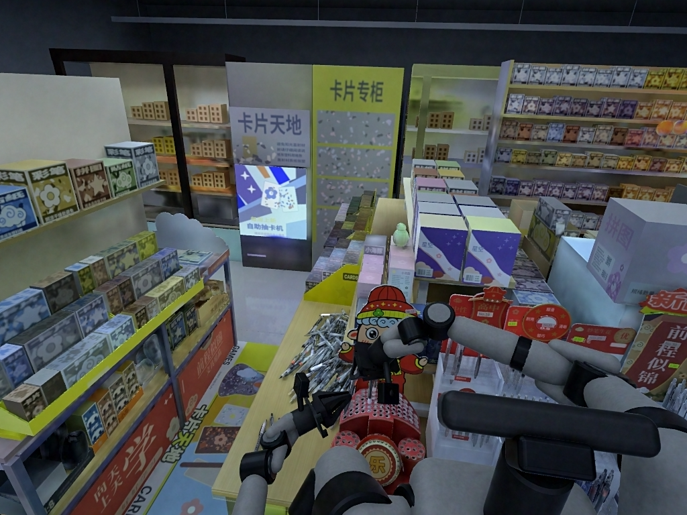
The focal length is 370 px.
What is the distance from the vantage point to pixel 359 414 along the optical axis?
1003mm

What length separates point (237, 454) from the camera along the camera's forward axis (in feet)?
3.473

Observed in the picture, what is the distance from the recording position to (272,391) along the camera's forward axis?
1.281 metres

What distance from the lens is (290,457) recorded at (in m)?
1.057

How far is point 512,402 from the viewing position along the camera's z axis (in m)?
0.324

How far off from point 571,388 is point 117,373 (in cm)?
169.7

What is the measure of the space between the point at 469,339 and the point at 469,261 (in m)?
0.426

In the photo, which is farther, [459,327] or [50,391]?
[50,391]

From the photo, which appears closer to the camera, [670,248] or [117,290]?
[670,248]

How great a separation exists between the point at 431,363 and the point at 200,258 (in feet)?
5.463

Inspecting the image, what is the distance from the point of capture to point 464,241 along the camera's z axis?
1075 mm

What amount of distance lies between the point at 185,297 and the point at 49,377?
2.236ft

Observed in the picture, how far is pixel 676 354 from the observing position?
891 millimetres

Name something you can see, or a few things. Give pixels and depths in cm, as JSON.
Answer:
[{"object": "purple box", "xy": [441, 251], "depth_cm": 109.9}]

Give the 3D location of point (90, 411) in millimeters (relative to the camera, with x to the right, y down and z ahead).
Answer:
(-959, 583, 1402)

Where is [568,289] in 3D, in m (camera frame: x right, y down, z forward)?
(0.744, 0.105, 1.224)

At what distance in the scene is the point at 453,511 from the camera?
0.377 metres

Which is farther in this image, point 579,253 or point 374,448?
point 579,253
